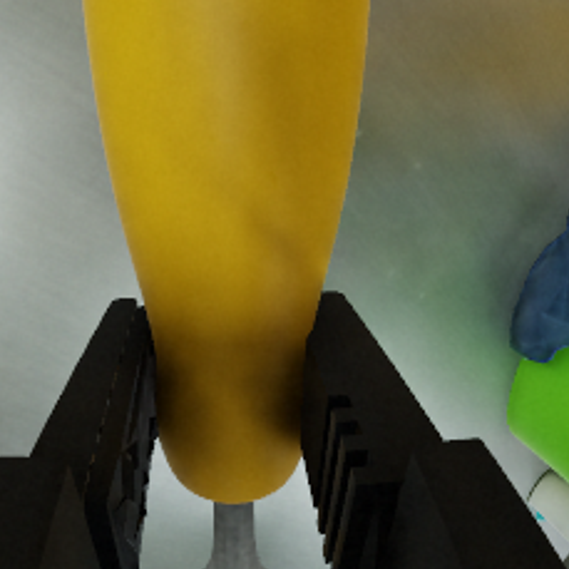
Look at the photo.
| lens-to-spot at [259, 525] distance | 375 mm |
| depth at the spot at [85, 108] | 209 mm |
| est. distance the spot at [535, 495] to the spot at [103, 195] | 778 mm |
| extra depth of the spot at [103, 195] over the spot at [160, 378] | 167 mm |
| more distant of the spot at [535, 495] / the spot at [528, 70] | the spot at [535, 495] |
